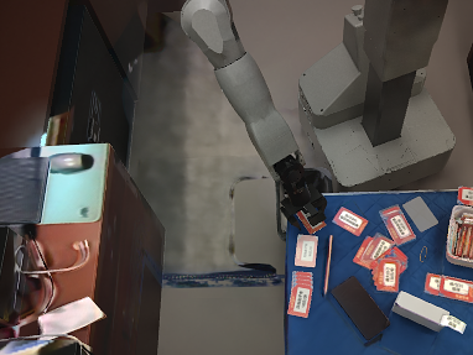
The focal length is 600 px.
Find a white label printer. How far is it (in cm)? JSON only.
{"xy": [421, 308], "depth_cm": 152.7}
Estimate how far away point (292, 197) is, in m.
1.609
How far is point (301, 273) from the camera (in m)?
1.673
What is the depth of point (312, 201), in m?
1.629
